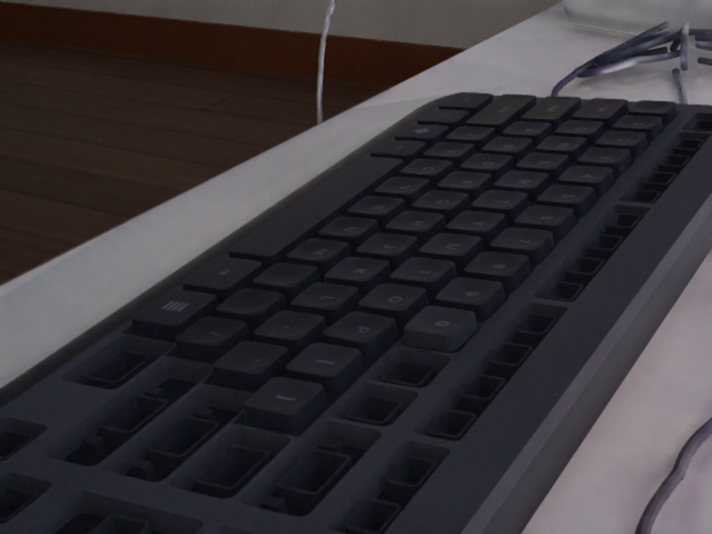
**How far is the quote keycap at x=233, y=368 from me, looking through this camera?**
318mm

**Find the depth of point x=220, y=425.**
313mm

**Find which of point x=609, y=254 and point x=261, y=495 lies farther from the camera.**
Point x=609, y=254

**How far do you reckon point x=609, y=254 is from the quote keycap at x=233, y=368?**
125mm

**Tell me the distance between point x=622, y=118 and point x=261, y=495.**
251mm

